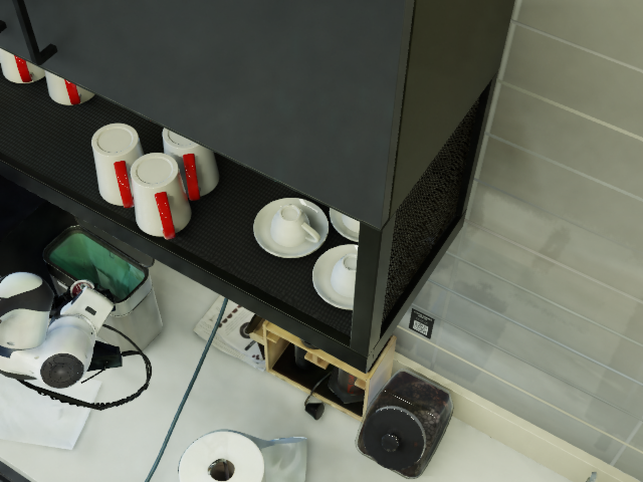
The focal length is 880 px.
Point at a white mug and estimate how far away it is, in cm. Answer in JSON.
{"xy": [159, 217], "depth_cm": 136.3}
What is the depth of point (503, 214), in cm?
141.1
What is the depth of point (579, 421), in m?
1.709
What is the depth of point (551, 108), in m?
1.209
